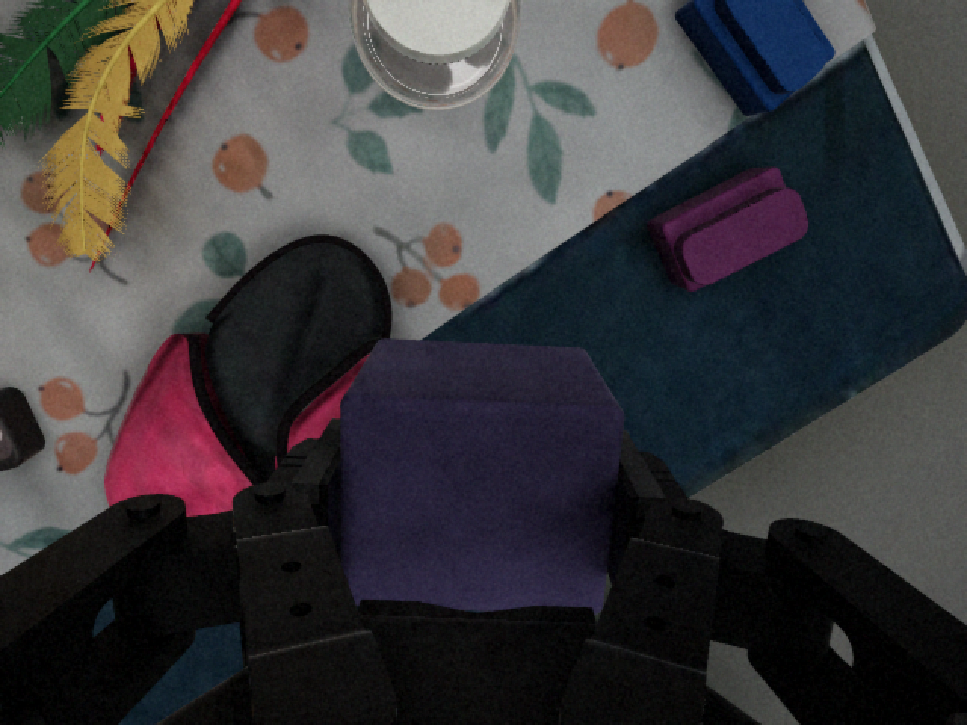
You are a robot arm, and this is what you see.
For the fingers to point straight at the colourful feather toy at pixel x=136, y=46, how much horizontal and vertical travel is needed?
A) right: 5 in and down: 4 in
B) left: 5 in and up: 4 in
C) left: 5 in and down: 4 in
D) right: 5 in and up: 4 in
B
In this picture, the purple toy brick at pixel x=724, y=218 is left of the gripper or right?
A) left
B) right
B
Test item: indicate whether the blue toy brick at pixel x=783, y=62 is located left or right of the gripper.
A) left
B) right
B
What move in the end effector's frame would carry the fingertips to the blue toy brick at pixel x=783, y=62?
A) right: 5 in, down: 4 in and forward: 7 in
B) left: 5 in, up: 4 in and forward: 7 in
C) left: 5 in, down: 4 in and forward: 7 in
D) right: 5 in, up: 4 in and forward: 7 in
D
